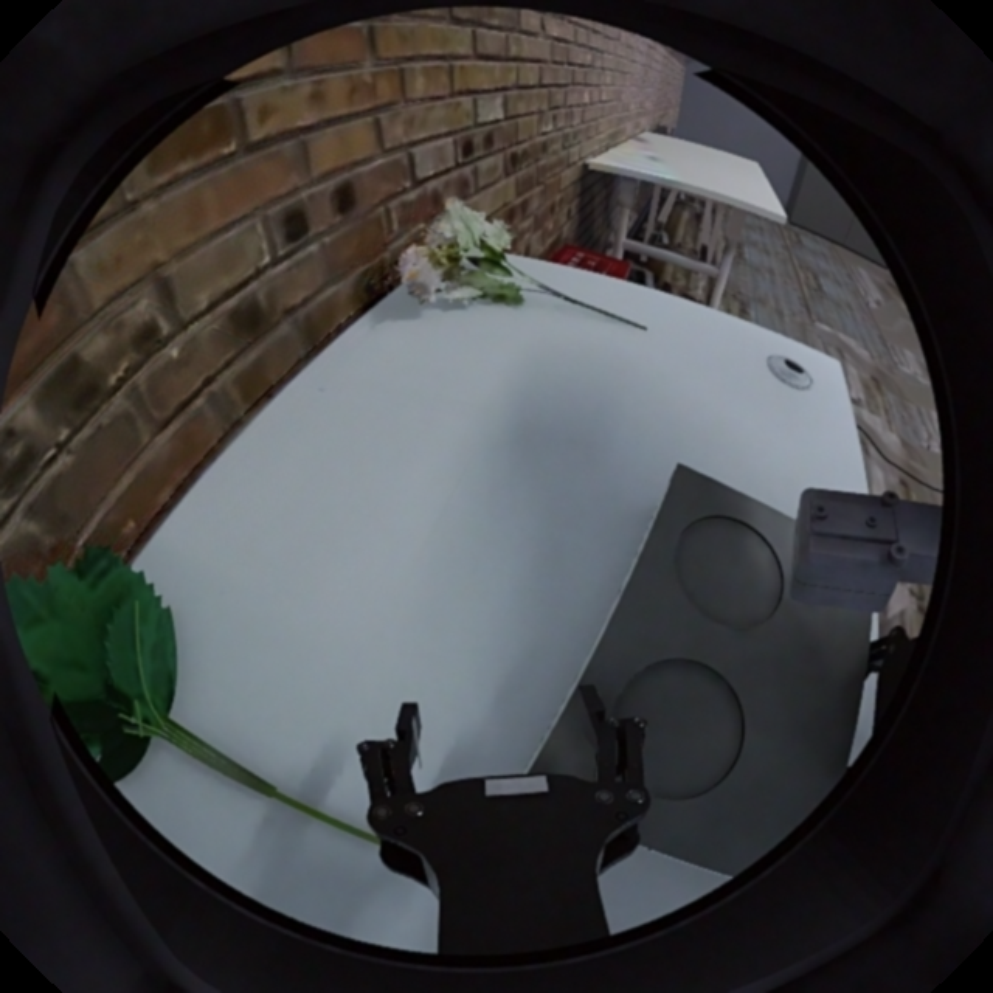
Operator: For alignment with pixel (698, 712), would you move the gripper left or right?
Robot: Right
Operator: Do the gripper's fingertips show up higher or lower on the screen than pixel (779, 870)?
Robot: Higher
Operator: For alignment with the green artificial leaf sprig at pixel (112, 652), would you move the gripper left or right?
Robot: Left
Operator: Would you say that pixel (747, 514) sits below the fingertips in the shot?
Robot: No
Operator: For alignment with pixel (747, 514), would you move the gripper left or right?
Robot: Right
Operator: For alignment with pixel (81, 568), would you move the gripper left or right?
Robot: Left
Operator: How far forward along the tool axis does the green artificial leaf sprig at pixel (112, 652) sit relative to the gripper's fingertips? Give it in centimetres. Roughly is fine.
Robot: 2 centimetres
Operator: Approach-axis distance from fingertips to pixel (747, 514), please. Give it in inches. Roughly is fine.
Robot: 4 inches
